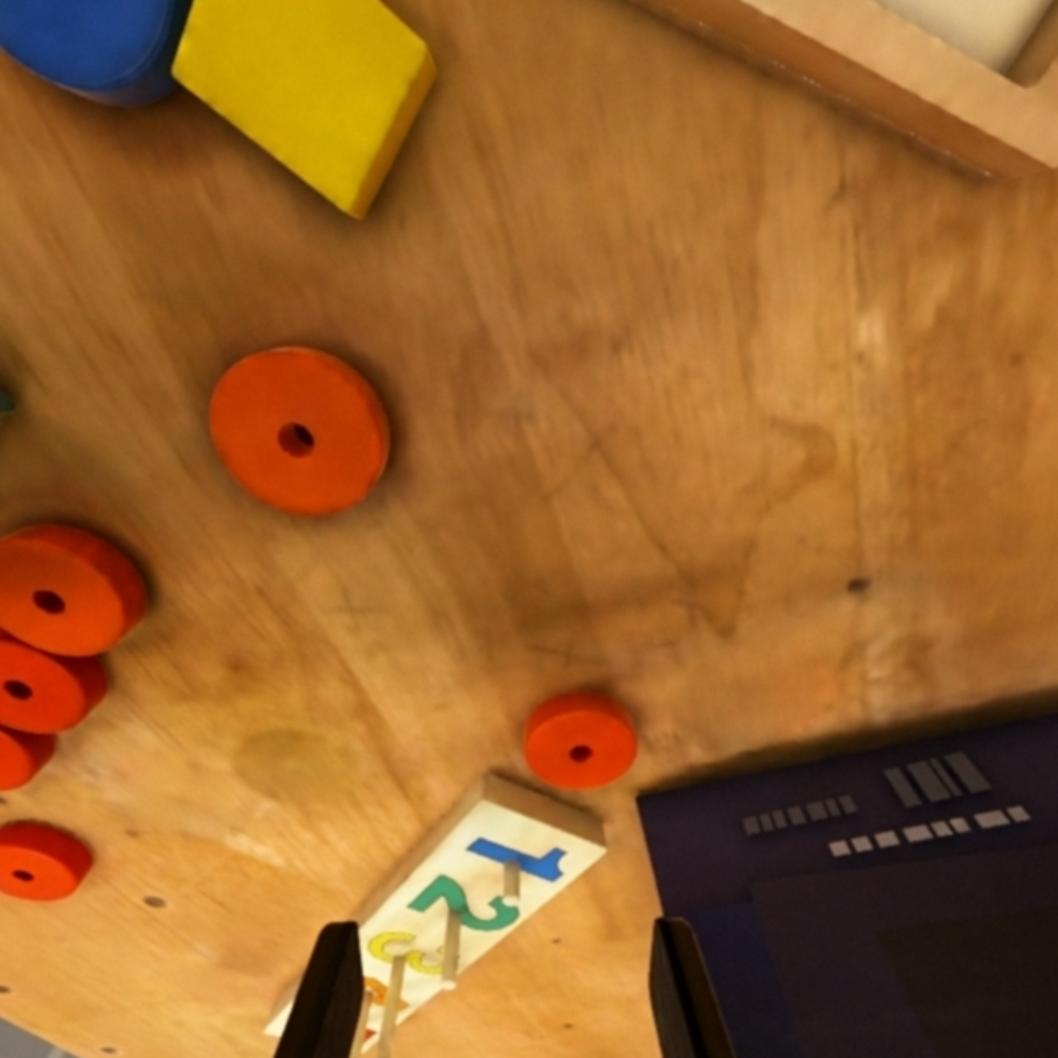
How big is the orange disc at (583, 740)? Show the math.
True size ≈ 3.5 cm
Edge pixels: (523, 740), (636, 740)
Size in pixels = 636 − 523 = 113 px
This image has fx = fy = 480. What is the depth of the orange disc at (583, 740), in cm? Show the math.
Distance = focal length × true size ÷ size in pixels = 480 × 3.5 ÷ 113 = 14.9 cm
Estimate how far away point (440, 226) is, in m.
0.097
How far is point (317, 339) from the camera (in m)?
0.106
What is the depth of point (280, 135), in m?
0.081
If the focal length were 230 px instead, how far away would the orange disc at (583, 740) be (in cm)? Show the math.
Distance = focal length × true size ÷ size in pixels = 230 × 3.5 ÷ 113 = 7.1 cm
